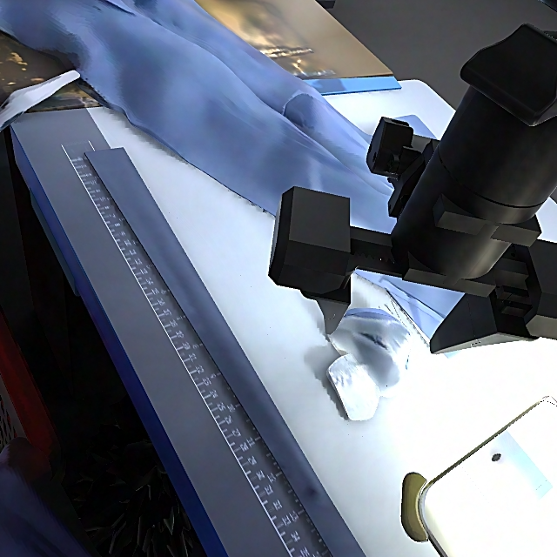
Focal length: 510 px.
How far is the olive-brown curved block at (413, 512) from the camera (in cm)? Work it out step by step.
Real size ~ 4.1 cm
Edge pixels: (412, 472), (414, 540)
Size in pixels = sqrt((414 - 412)**2 + (540 - 472)**2) = 68 px
Depth = focal length * real size / size in pixels = 510 * 4.1 / 68 = 30.8 cm
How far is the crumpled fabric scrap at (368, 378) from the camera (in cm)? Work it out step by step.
Real size ~ 8.3 cm
Edge pixels: (367, 419), (370, 308)
Size in pixels = sqrt((370 - 367)**2 + (419 - 308)**2) = 111 px
Depth = focal length * real size / size in pixels = 510 * 8.3 / 111 = 38.1 cm
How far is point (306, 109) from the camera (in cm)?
49.4
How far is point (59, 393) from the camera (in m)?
1.062
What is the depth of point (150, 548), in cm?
87.3
